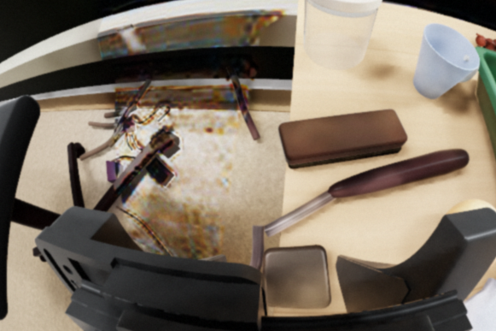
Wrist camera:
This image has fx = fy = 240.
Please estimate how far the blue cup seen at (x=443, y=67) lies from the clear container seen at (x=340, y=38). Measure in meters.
0.112 meters

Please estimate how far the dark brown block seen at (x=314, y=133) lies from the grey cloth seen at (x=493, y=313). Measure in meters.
0.281 meters

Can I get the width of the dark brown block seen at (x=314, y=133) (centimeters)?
4.4 centimeters

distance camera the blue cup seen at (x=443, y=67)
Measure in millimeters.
198 millimeters

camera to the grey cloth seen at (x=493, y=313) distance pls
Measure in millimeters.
141 millimeters

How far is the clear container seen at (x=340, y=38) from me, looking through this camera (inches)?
9.0 inches

